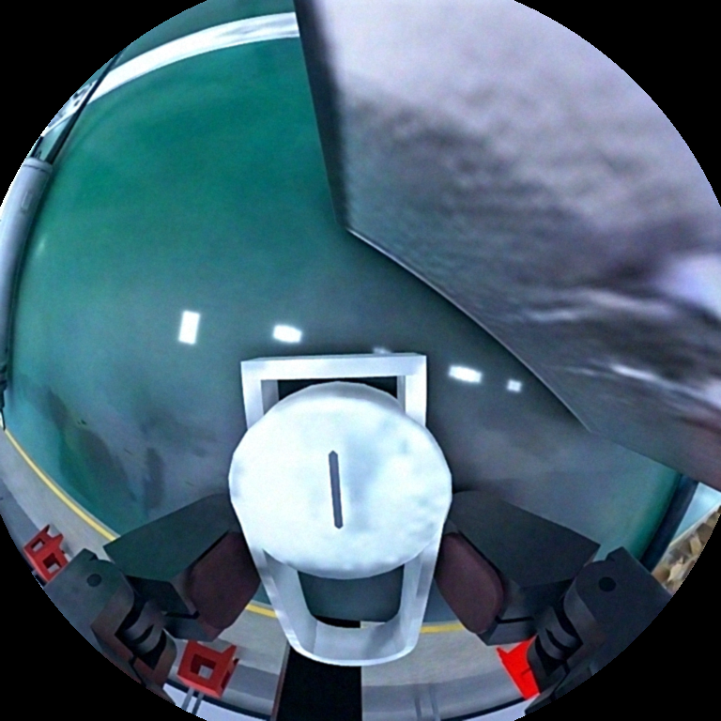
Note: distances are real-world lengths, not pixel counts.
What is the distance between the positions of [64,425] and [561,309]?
0.224m

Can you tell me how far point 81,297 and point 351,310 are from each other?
140 millimetres

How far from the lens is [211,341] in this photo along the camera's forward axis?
8.5 cm

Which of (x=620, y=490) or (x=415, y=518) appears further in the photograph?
(x=620, y=490)

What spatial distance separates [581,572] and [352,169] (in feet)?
0.327

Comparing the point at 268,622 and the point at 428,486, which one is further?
the point at 268,622

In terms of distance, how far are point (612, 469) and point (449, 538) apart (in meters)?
0.115

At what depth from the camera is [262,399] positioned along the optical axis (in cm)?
6.4

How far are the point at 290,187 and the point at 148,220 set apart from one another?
66mm

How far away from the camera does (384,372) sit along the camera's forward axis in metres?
0.063

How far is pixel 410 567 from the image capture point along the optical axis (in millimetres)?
75

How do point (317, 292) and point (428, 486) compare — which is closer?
point (428, 486)

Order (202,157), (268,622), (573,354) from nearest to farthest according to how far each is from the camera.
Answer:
1. (573,354)
2. (202,157)
3. (268,622)

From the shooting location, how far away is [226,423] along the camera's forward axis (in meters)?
0.087

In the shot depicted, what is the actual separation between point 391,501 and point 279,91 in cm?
16.5

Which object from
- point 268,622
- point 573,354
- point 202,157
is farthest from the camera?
point 268,622

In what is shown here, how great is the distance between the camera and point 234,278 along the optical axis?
83 millimetres

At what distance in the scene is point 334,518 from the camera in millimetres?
61

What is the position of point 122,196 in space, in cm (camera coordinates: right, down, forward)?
(-11.7, -8.0, 7.8)

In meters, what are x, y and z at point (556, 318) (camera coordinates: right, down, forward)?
(0.037, -0.008, 0.042)

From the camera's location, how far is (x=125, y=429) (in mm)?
87

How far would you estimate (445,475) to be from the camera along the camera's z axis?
0.061m

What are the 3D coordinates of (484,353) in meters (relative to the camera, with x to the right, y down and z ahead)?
(0.043, -0.002, 0.086)
